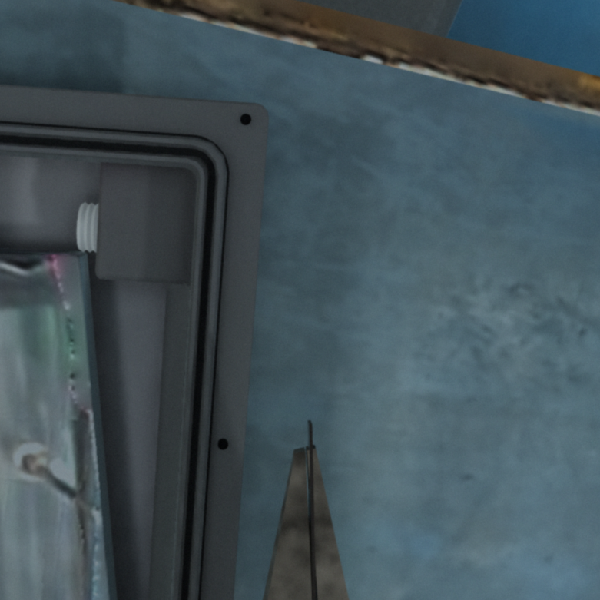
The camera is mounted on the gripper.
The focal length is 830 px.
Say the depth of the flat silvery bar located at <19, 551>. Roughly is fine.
20 cm
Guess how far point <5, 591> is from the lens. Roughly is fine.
20 cm
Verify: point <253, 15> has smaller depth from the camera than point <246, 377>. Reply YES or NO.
NO
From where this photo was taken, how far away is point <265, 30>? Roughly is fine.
22 cm
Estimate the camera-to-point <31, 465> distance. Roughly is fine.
20 cm
